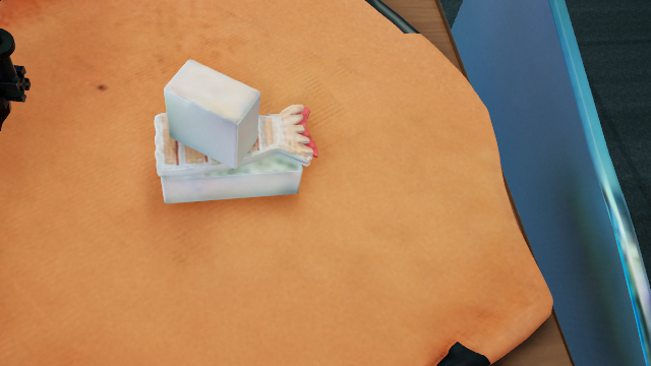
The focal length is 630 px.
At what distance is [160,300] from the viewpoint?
0.920ft

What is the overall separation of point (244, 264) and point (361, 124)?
4.18 inches

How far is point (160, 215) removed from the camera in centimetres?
30.3

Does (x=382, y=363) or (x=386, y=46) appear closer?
(x=382, y=363)

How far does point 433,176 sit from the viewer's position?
337 millimetres

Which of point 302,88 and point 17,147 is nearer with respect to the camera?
point 17,147

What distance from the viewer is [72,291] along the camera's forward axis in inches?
10.91

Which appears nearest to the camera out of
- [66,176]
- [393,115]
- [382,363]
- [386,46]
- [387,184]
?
[382,363]

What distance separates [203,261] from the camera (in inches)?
11.54

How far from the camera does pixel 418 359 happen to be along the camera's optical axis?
0.281 m

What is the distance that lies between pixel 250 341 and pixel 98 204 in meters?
0.099

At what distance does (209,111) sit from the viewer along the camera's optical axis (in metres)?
0.260

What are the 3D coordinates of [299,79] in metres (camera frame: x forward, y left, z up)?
(0.360, 0.015, 0.059)

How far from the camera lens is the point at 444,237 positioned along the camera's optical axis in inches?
12.51

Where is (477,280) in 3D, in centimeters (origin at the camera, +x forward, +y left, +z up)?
(30.8, -7.4, -4.7)

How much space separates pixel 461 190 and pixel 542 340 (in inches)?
3.34

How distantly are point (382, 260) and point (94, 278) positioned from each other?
134mm

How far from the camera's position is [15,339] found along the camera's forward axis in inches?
10.36

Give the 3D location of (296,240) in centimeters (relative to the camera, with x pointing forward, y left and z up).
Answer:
(30.6, 1.4, -2.8)

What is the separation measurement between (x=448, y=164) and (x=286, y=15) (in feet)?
0.448

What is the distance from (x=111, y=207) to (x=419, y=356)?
0.160 meters

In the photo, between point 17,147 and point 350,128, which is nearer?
point 17,147

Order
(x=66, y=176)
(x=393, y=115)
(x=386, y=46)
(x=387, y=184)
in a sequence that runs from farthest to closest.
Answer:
(x=386, y=46)
(x=393, y=115)
(x=387, y=184)
(x=66, y=176)
